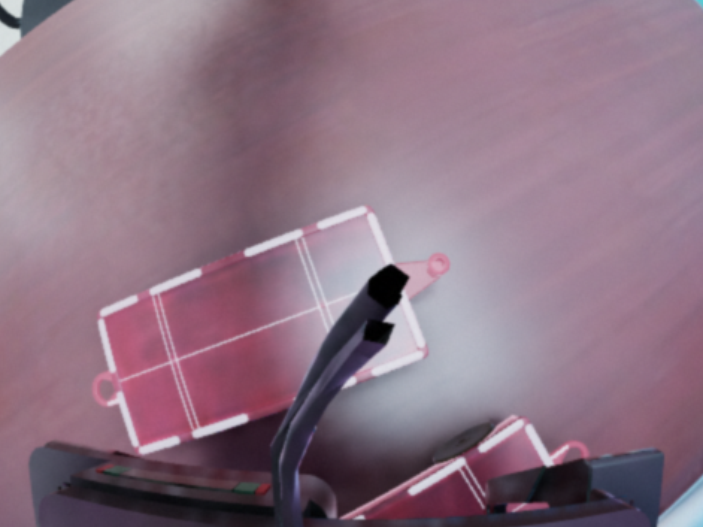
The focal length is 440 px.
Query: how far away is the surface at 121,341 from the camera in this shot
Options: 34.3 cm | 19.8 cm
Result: 19.8 cm
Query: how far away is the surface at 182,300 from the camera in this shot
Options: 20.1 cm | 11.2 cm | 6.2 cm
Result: 20.1 cm
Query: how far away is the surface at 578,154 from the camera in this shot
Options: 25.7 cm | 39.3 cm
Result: 25.7 cm
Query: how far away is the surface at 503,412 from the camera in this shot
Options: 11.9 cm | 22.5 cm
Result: 22.5 cm
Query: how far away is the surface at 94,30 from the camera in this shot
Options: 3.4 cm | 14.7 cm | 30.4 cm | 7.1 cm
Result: 30.4 cm
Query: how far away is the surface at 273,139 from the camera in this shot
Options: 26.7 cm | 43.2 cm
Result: 26.7 cm
